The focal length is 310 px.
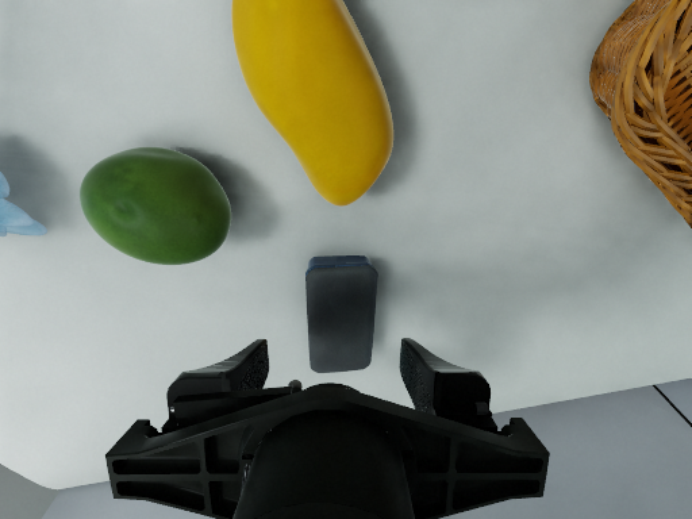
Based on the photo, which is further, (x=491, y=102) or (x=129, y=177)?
(x=491, y=102)

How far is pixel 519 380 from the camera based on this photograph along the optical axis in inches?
13.00

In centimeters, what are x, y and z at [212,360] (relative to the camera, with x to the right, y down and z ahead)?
(-13.4, 10.1, 31.6)

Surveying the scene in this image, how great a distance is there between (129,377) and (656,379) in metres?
0.553

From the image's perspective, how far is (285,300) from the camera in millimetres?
274

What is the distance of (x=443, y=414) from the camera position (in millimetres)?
136

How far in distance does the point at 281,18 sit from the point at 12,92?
18.5cm

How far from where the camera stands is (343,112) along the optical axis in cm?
14.7

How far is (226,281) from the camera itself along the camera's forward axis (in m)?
0.264

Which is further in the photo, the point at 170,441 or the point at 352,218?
the point at 352,218

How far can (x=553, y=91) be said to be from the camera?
18.7cm

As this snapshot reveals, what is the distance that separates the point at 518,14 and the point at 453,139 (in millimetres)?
68

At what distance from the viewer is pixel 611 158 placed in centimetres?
20.8

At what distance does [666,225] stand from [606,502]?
24.2 centimetres

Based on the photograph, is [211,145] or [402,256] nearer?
[211,145]

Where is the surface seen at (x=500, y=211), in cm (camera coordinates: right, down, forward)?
(11.3, -3.5, 22.9)

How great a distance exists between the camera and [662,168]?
120 millimetres

